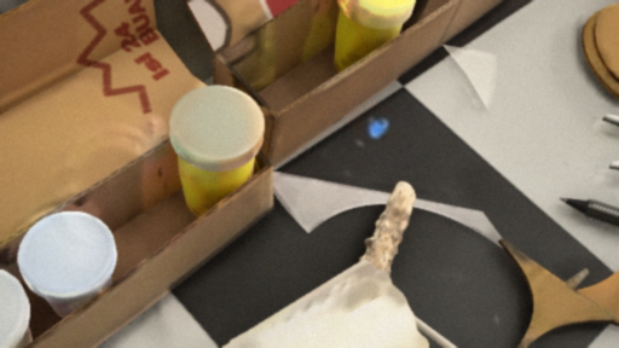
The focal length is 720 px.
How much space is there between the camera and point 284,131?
27.0 centimetres

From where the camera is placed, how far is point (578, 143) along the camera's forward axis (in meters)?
0.312

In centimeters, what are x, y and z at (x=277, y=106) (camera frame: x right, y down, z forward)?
(-1.3, -2.8, 29.9)

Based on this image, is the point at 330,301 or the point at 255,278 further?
the point at 255,278

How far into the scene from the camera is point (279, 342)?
19.5cm

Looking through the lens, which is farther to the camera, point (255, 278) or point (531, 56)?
point (531, 56)

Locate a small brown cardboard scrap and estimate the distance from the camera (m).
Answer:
[548,289], 0.262 m

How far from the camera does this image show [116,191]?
0.241 meters

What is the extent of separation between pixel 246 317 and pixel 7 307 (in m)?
0.080

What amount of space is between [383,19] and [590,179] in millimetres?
113

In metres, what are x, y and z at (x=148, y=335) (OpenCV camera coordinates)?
(-0.055, 0.055, 0.242)

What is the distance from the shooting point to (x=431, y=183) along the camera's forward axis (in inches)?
11.45

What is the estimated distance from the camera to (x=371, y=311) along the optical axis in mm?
196

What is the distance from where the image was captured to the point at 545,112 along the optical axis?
0.320 m

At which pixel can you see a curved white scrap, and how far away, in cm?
(318, 196), 27.8 cm

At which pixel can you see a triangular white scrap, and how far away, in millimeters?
(485, 85), 321 millimeters

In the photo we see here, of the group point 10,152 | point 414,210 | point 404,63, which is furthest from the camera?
point 404,63

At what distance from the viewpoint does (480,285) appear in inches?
10.53

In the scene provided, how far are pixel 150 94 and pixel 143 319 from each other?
0.078 m

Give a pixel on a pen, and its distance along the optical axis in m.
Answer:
(589, 212), 0.285 m

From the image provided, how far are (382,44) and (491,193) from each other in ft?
0.247
